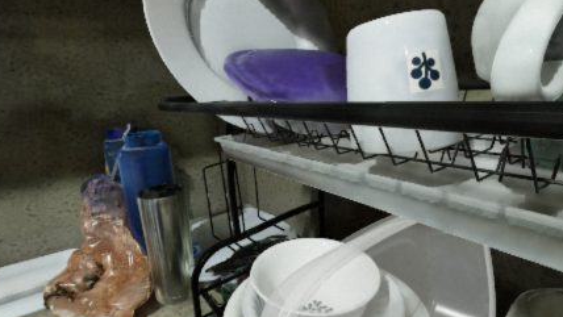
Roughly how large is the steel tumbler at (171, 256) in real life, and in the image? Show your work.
Real size ≈ 19.9 cm
Edge pixels: (159, 184), (179, 302)
Apparent size = √((179 - 159)² + (302 - 184)²) = 120 px
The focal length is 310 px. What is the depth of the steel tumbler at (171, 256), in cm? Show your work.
Distance from the camera = focal length · real size / apparent size = 310 · 19.9 / 120 = 51.4 cm
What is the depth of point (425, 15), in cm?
20.7
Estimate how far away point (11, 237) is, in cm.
65.1
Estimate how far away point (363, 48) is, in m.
0.222
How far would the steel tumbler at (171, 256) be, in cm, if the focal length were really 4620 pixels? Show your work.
Distance from the camera = focal length · real size / apparent size = 4620 · 19.9 / 120 = 766.1 cm
